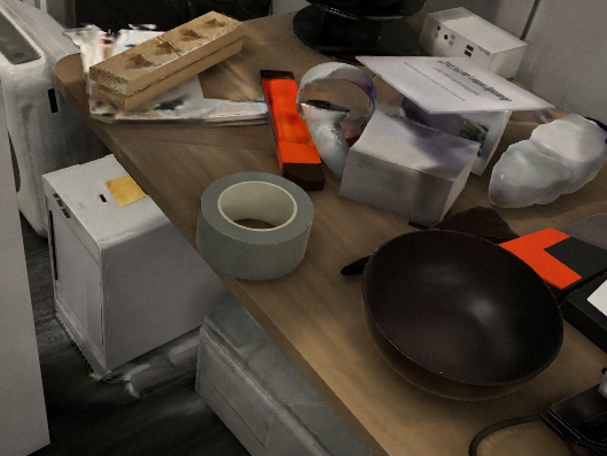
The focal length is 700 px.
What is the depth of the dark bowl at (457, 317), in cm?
61.6
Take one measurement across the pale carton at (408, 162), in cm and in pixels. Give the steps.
Real size ≈ 10.6 cm
Edges: (392, 213), (421, 126)
Size in pixels = sqrt((421 - 392)^2 + (213 - 126)^2) = 92 px
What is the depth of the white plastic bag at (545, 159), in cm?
82.7
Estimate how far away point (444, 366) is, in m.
0.612
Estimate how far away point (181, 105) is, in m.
0.851
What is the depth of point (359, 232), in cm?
73.5
